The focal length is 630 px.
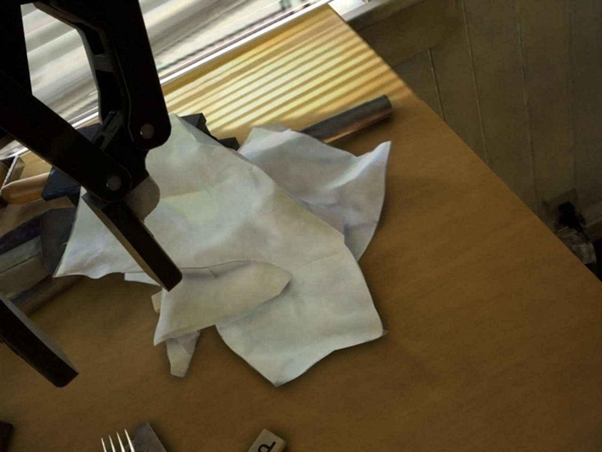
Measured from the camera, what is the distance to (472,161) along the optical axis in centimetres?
51.9

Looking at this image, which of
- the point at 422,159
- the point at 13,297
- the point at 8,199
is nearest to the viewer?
the point at 422,159

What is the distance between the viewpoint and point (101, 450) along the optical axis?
449 mm

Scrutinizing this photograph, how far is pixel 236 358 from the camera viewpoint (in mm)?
464

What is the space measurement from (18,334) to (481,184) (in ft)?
1.282

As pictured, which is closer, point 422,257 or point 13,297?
point 422,257

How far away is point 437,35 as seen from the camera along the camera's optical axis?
888 mm

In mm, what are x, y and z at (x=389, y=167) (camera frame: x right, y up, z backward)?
(77, 50, -547)

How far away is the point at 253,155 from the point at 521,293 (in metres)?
0.251

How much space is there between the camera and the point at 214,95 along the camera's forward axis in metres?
0.726

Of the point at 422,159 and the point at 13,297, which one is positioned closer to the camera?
the point at 422,159

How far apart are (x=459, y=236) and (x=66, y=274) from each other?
11.80 inches

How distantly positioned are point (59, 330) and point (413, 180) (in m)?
0.330

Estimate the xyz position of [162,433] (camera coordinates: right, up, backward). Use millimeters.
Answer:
(-97, -145, -441)

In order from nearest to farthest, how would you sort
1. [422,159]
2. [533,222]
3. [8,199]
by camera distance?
[533,222] → [422,159] → [8,199]

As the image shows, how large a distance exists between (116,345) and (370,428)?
22.9cm

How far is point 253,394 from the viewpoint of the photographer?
43.8 centimetres

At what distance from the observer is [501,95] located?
1021 mm

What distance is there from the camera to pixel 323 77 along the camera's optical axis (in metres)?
0.676

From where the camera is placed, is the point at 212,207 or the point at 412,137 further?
the point at 412,137

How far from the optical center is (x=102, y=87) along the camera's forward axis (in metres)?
0.203

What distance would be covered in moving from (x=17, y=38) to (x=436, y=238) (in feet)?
1.188

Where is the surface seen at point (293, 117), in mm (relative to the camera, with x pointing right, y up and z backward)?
(-7, 111, -645)
